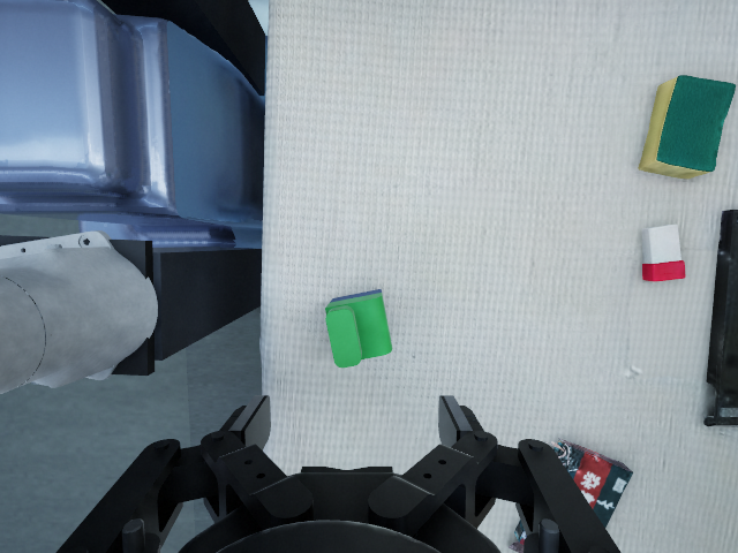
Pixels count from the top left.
Between the green brick at column 361, row 336 and the spot at column 216, row 47, the distance is 60 cm.
The real-world distance between the spot at column 142, row 466 and the spot at column 24, row 282 is approximately 31 cm.
Measured from the camera, the spot at column 466, row 411 is 17 cm away.
The estimated distance from the spot at column 453, row 502 to the spot at column 43, row 156 is 55 cm.
Straight-line distance, the spot at column 336, row 369 to the spot at column 466, row 411: 31 cm.
